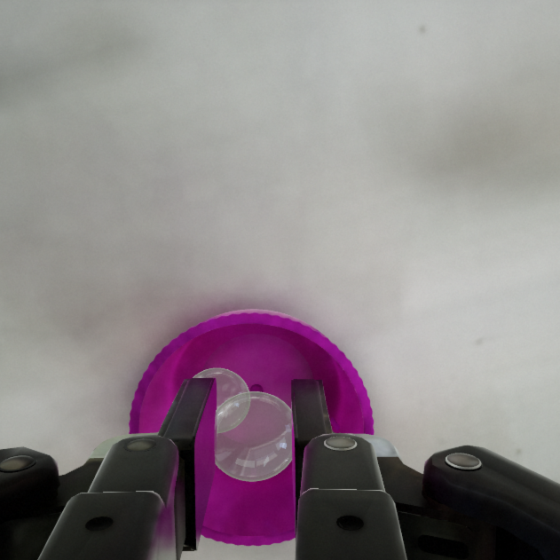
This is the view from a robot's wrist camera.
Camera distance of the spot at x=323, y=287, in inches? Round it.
approximately 7 in
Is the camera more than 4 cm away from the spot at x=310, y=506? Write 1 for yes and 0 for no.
1
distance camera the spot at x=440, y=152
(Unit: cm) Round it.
approximately 18 cm
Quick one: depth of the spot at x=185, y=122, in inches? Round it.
approximately 7 in
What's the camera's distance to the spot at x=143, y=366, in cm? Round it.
approximately 19 cm
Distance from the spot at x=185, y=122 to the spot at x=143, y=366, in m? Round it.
approximately 0.07 m
